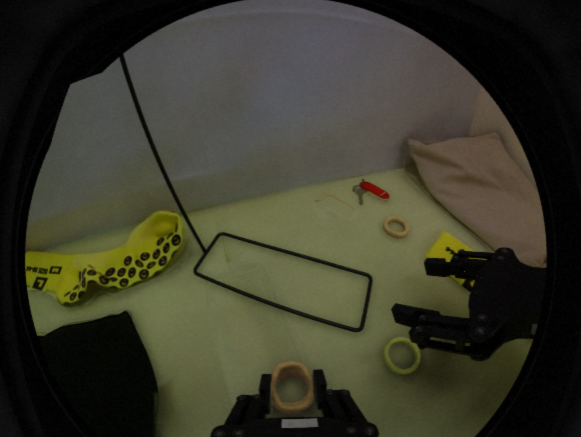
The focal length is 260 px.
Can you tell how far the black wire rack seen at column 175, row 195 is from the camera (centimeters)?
24.9 centimeters
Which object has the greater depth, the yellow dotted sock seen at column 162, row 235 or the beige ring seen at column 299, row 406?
the yellow dotted sock
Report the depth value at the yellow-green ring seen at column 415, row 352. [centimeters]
20.6 centimeters
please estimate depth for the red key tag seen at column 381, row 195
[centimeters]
39.1 centimeters
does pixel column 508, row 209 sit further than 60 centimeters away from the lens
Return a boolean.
false
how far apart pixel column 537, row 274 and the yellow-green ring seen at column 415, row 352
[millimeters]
141 millimeters
